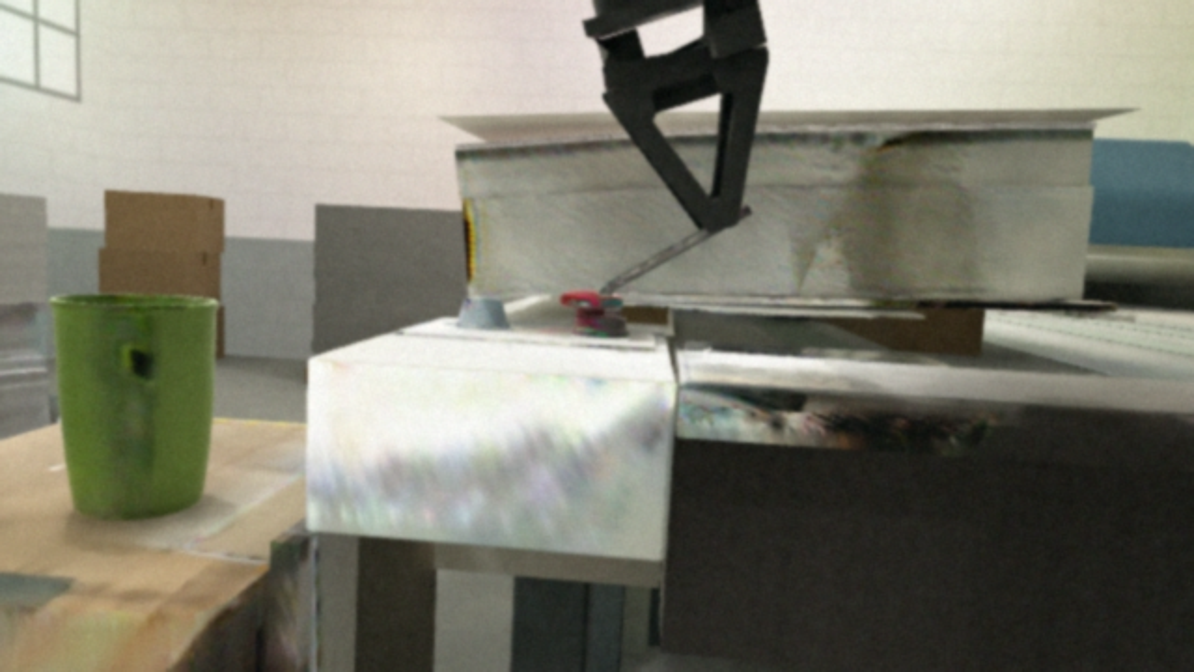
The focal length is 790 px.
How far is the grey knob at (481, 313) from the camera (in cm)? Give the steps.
Physical span: about 2.7 cm
Edge pixels: (458, 313), (505, 313)
Apparent span = 505 - 458 = 47 px
Distance = focal length * physical span / apparent span = 790 * 2.7 / 47 = 45.4 cm
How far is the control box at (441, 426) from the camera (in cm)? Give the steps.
Physical span: about 14.8 cm
Edge pixels: (308, 419), (673, 440)
Apparent span = sqrt((673 - 308)^2 + (440 - 419)^2) = 366 px
Distance = focal length * physical span / apparent span = 790 * 14.8 / 366 = 31.9 cm
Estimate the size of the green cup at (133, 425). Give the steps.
Physical span: about 11.8 cm
Edge pixels: (133, 294), (133, 520)
Apparent span = 520 - 294 = 226 px
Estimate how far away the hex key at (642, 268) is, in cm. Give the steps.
Physical span: about 5.9 cm
Edge pixels: (599, 294), (706, 231)
Apparent span = sqrt((706 - 599)^2 + (294 - 231)^2) = 124 px
Distance = focal length * physical span / apparent span = 790 * 5.9 / 124 = 37.6 cm
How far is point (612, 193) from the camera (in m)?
0.495
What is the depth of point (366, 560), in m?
0.431
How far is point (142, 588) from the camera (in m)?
0.298
